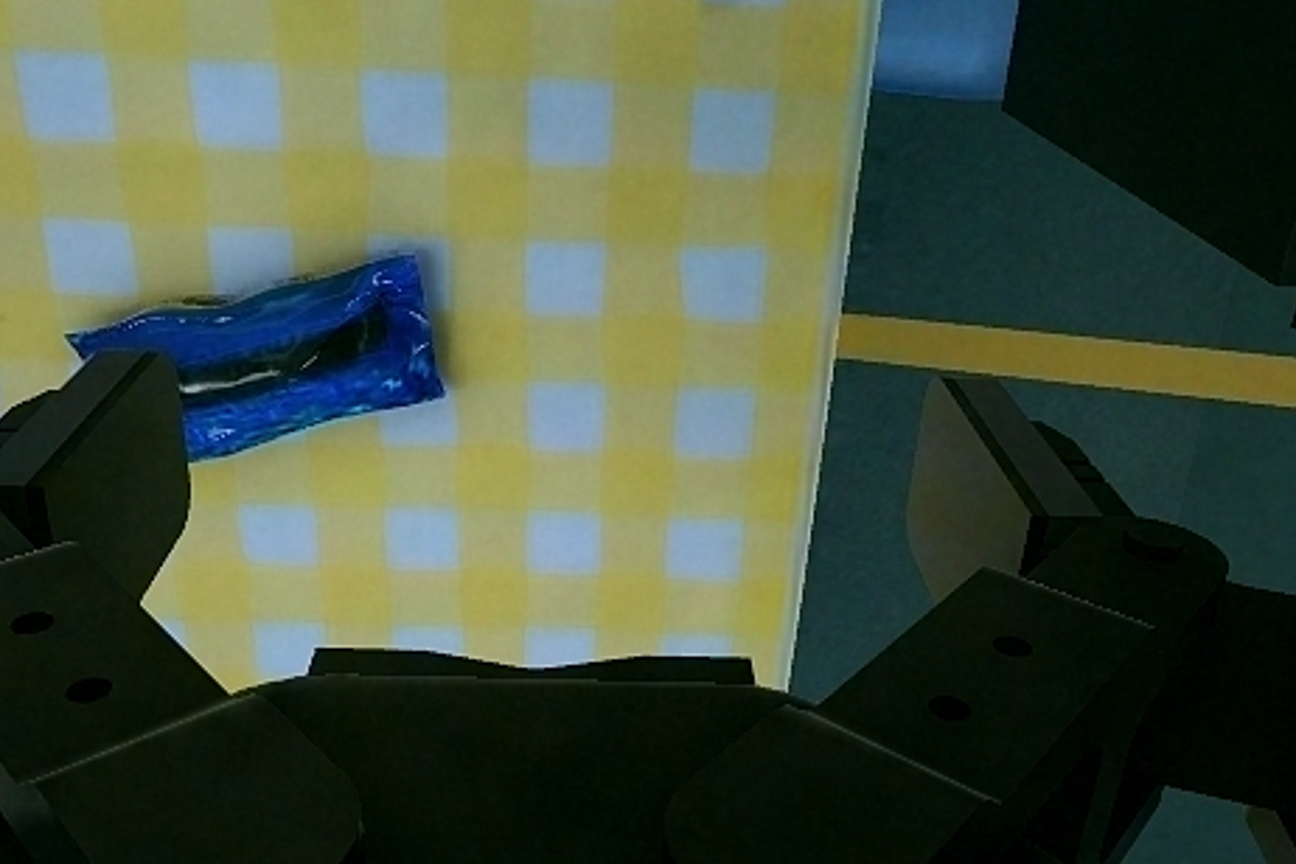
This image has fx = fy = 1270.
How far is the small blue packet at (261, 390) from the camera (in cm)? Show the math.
Actual size ≈ 4.9 cm
Edge pixels: (241, 300), (272, 440)
Size in the image = sqrt((272 - 241)^2 + (440 - 300)^2) = 143 px
Distance = focal length * actual size / size in the image = 1270 * 4.9 / 143 = 43.5 cm
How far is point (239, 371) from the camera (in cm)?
42.2
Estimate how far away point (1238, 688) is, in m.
0.102
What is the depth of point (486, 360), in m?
0.460
